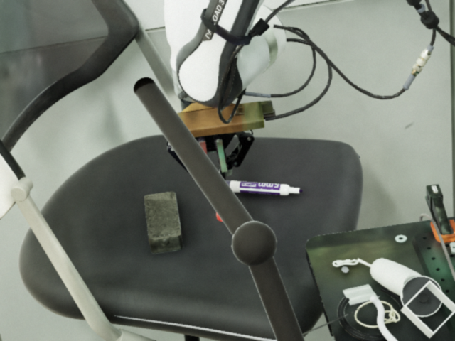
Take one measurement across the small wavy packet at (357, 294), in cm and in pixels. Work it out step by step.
Actual span ≈ 3.6 cm
Opposite edges: (347, 297), (373, 291)
Span in pixels = sqrt((373 - 347)^2 + (297 - 291)^2) = 27 px
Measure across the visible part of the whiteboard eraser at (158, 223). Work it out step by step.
Actual span ≈ 5.0 cm
Opposite edges: (147, 225), (179, 220)
Span in pixels = sqrt((179 - 147)^2 + (225 - 220)^2) = 32 px
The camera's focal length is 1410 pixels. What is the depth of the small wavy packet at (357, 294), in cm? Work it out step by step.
Distance = focal length * actual span / span in pixels = 1410 * 3.6 / 27 = 188.0 cm
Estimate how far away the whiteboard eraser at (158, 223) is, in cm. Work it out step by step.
Distance = focal length * actual span / span in pixels = 1410 * 5.0 / 32 = 220.3 cm
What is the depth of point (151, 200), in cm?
221.0
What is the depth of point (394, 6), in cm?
249.6
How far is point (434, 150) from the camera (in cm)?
267.2
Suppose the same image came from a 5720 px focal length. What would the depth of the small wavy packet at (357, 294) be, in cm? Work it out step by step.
Distance = focal length * actual span / span in pixels = 5720 * 3.6 / 27 = 762.7 cm
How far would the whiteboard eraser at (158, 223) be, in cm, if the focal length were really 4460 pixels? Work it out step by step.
Distance = focal length * actual span / span in pixels = 4460 * 5.0 / 32 = 696.9 cm
